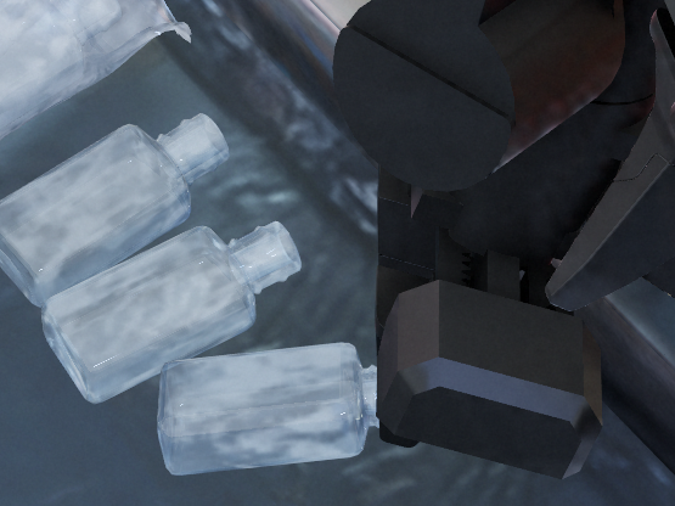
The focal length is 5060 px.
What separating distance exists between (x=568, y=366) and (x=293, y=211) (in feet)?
0.74

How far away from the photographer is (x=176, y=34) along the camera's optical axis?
1.68 meters

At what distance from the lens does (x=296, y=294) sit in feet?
5.31

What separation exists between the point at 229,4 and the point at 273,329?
0.13 m

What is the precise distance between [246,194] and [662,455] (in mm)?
166

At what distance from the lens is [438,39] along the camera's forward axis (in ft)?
4.43

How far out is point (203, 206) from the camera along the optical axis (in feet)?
5.38

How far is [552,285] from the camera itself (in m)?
1.25

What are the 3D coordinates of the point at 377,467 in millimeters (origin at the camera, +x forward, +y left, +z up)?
(1582, -13, -67)

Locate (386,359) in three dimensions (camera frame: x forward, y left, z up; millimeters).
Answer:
(1435, -14, -30)

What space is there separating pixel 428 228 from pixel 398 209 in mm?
11

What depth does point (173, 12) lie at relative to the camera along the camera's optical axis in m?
1.68

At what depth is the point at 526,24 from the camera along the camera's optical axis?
1352 millimetres

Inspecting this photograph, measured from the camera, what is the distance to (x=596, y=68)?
4.523ft
